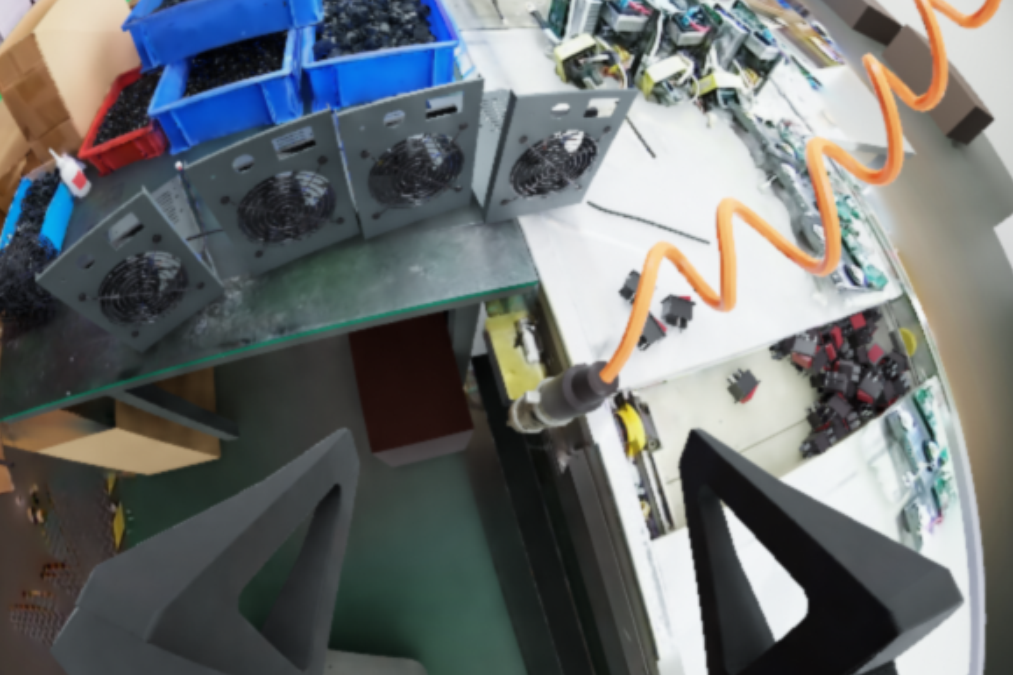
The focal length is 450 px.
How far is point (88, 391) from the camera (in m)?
0.34
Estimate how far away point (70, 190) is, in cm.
39.2
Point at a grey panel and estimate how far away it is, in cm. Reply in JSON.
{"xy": [412, 169], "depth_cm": 36.2}
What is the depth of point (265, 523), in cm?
6.9
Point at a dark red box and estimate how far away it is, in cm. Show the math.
Position in the image: (393, 402)
Endpoints: (361, 401), (460, 378)
Size in the image = sqrt((460 - 361)^2 + (401 - 378)^2) = 102 px
Real size ≈ 18.9 cm
Depth = focal length * real size / size in the image = 450 * 18.9 / 102 = 83.4 cm
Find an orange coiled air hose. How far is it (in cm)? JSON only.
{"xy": [666, 251], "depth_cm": 24.6}
